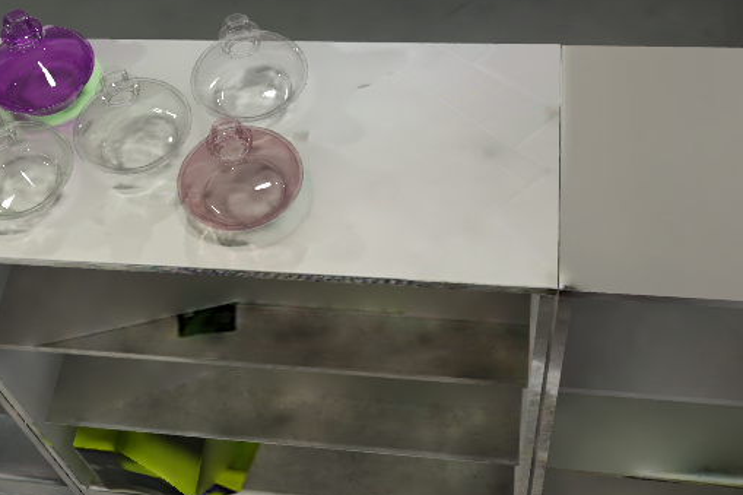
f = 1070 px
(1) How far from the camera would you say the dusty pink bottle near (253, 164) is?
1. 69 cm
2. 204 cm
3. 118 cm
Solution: 3
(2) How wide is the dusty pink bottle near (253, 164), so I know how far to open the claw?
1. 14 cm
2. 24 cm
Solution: 1
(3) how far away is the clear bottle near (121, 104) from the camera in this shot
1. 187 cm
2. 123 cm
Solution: 2
